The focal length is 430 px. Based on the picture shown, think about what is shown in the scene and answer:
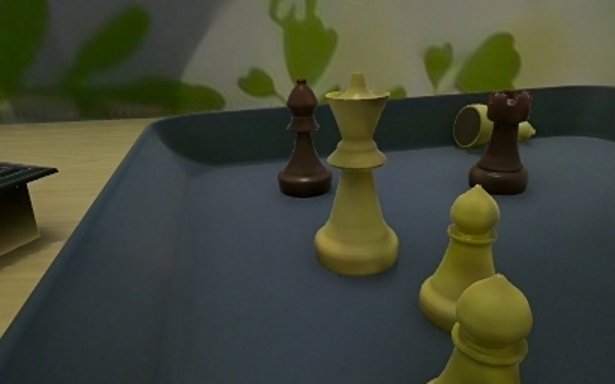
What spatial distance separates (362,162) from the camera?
12.2 cm

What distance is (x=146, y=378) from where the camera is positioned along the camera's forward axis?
8.6cm

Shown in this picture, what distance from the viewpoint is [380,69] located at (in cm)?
39.8

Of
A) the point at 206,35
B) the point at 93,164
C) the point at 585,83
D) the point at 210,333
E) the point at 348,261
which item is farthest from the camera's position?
the point at 585,83

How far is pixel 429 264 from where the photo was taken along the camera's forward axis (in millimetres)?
133

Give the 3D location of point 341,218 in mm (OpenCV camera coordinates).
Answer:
(10, 8, 130)

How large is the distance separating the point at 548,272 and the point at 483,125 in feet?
0.421

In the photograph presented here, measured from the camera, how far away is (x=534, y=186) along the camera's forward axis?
19.4 centimetres

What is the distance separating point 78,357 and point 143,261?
0.151 feet

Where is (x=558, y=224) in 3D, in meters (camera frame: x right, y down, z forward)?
(0.091, 0.012, 0.157)

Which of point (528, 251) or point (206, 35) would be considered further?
point (206, 35)

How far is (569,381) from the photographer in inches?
3.43

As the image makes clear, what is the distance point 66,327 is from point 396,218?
0.398ft

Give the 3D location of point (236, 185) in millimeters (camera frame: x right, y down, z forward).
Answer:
(-35, -3, 211)

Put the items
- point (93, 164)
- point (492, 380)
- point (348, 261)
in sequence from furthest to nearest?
point (93, 164), point (348, 261), point (492, 380)

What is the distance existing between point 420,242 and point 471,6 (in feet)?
0.992

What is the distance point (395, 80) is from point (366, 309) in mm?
327

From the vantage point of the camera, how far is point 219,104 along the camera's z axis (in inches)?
16.01

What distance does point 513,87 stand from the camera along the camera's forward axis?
15.96 inches

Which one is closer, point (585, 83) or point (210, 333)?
point (210, 333)

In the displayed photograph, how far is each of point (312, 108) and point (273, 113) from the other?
0.228 feet

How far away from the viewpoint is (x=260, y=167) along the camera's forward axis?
237mm

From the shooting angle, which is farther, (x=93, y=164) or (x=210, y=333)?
(x=93, y=164)
